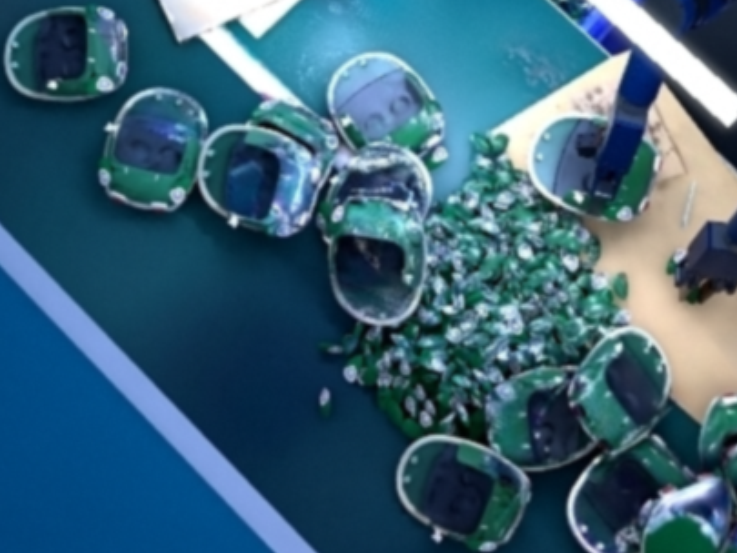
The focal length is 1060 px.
Q: Find the depth of the green housing at pixel (608, 397). (Unit: m) Format: JSON
A: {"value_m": 1.39}
Q: Can you tell if the point at (164, 59) is more than 0.7 metres away from the camera? Format: JSON
A: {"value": true}
Q: How far away does the point at (488, 301) sit from the point where this was shot in m? Format: JSON
A: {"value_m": 1.47}
Q: camera to the point at (428, 522) distance pls
(Unit: m) Format: JSON
A: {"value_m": 1.47}
Q: depth of the point at (561, 353)
(Unit: m) Format: JSON
A: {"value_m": 1.45}
Q: Report the depth value at the point at (543, 373). (Unit: m) Format: JSON
A: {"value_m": 1.43}
Q: The green housing at pixel (608, 397) from the point at (488, 301), distance in m? Format: JSON
A: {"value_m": 0.21}
Q: More than 3 metres between the camera and the point at (381, 459)? Format: JSON
A: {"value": false}
